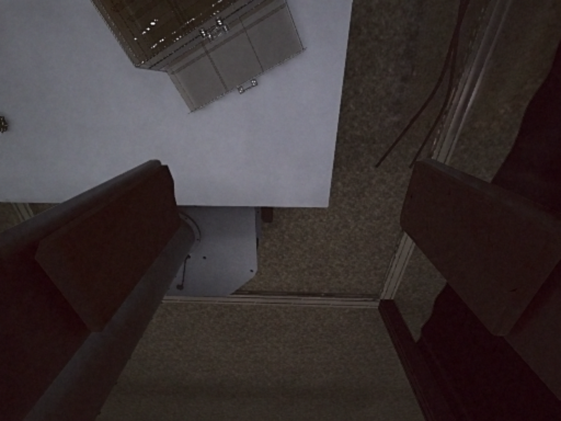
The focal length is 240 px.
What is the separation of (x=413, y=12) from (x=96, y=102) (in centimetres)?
101.7

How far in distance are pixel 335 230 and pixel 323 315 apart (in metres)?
0.655

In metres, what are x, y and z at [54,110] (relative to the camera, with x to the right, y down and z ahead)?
(-0.422, -0.187, 0.440)

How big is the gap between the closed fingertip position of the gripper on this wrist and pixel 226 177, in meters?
0.432

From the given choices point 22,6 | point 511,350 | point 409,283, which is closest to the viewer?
point 22,6

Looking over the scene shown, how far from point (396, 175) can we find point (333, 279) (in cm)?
67.9

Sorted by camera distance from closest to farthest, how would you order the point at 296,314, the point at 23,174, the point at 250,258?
the point at 23,174 < the point at 250,258 < the point at 296,314

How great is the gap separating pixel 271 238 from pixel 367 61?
2.921 feet

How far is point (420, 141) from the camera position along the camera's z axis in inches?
40.46

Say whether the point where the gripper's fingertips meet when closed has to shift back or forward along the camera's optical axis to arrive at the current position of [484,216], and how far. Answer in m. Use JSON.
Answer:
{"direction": "back", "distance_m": 0.035}

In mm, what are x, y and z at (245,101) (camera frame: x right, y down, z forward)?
(-63, -198, 430)

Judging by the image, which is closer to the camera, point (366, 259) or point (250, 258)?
point (250, 258)

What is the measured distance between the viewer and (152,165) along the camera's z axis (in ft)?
0.256

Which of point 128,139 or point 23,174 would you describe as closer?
point 128,139

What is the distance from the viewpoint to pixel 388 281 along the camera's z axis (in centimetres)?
135.3

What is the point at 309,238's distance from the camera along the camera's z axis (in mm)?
1269

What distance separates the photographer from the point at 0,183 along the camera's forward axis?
20.09 inches

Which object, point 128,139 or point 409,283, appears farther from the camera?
point 409,283

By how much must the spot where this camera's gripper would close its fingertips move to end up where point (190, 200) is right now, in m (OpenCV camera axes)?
(-0.204, -0.017, 0.436)

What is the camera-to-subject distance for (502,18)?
0.799 meters

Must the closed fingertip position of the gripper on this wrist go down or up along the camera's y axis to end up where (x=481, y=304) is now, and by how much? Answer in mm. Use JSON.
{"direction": "down", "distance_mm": 27}

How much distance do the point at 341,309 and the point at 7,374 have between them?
166.6 cm

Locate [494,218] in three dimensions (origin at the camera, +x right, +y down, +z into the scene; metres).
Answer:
(0.045, 0.002, 0.050)

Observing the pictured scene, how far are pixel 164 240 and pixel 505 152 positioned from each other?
1440 millimetres

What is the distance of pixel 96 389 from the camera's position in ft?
1.272

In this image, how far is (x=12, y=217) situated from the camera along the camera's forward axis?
4.027ft

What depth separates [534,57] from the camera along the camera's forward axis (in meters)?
0.881
